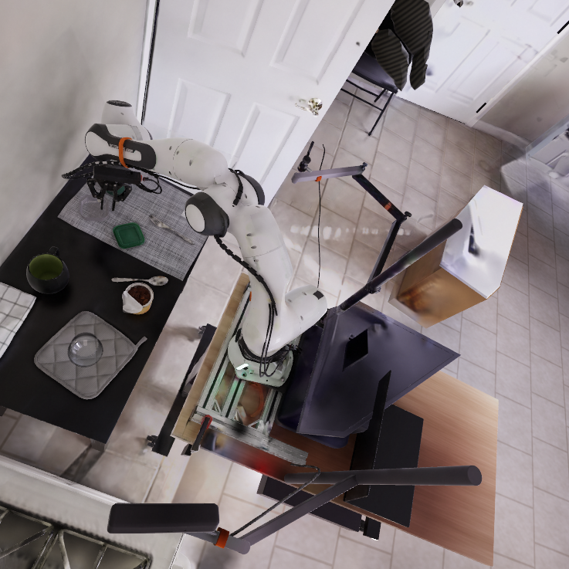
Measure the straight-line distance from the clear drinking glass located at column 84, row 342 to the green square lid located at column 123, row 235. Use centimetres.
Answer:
39
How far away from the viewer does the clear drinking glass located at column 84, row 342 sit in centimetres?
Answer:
120
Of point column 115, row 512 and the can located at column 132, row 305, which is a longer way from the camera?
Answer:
can located at column 132, row 305
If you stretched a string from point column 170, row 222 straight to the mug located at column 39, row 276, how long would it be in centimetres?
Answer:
45
